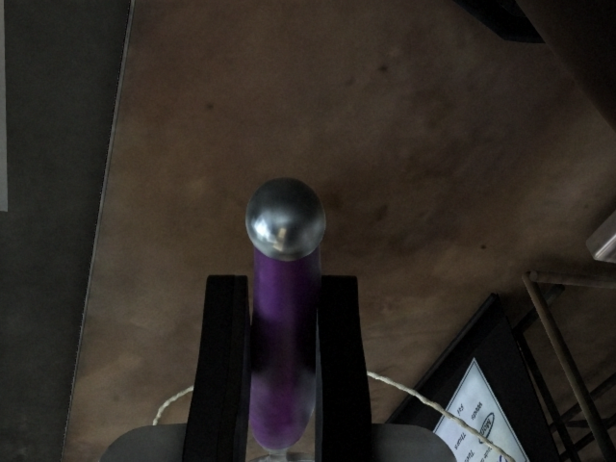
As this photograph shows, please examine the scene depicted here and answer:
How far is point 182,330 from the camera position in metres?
0.266

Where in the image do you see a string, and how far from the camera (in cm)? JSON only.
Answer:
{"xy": [499, 450], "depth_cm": 22.9}

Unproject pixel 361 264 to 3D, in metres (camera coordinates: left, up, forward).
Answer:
(-0.021, -0.013, 0.250)

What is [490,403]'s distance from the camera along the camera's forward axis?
0.879ft

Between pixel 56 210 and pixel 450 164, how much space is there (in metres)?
0.131

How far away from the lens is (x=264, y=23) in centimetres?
16.9

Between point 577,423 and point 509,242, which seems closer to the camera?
point 509,242

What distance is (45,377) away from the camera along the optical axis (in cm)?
28.5

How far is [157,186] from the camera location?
20.6cm

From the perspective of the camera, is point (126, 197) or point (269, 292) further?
point (126, 197)

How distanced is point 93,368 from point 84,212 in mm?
92

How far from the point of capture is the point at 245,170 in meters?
0.206

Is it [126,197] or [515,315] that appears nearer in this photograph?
[126,197]

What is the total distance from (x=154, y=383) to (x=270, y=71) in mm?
171

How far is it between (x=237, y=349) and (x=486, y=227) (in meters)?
0.169

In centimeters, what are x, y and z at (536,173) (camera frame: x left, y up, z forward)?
(-7.9, 2.0, 22.7)

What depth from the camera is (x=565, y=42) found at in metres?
0.083

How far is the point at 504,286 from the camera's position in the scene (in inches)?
10.86
